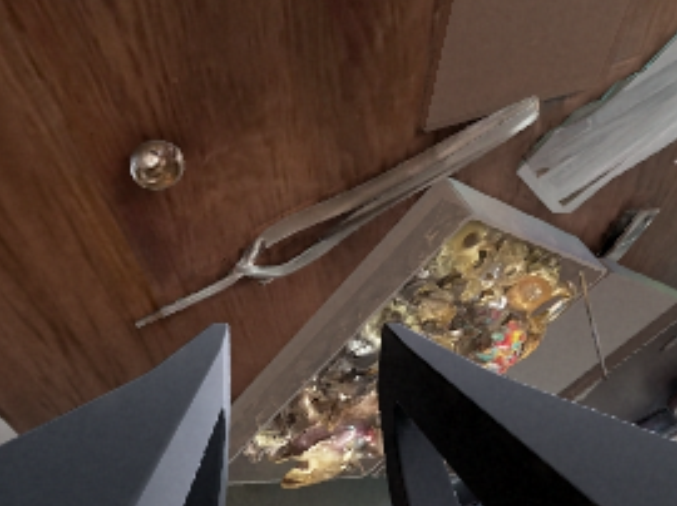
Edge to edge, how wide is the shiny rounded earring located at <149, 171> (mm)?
11 millimetres
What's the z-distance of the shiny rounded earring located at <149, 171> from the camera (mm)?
Close to 146 millimetres.
